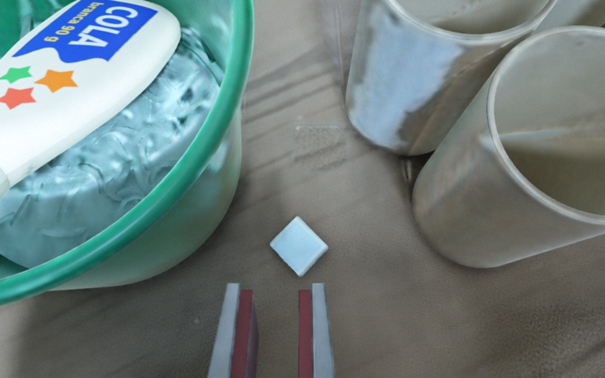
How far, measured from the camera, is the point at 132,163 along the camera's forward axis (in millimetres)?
192

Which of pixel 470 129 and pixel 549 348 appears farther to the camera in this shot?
pixel 549 348

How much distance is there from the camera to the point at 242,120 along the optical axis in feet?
0.769

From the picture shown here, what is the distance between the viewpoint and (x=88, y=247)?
109mm

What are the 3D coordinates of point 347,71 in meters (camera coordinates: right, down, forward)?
(0.024, -0.063, 0.242)

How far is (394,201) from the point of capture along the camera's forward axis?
22.1cm

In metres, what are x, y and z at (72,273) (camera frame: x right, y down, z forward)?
(-0.055, 0.020, 0.110)

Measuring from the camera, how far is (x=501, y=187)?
13.2 centimetres

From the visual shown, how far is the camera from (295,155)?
0.229 metres

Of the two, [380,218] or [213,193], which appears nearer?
[213,193]

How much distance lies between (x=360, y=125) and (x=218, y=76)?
0.238ft

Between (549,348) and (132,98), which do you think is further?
(549,348)

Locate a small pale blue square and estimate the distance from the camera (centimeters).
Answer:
[290, 247], 21.2 centimeters

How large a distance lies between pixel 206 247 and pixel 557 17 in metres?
0.194

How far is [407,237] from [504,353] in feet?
0.214

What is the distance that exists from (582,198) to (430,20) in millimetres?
104

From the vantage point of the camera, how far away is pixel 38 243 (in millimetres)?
186

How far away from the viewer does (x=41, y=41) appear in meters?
0.174
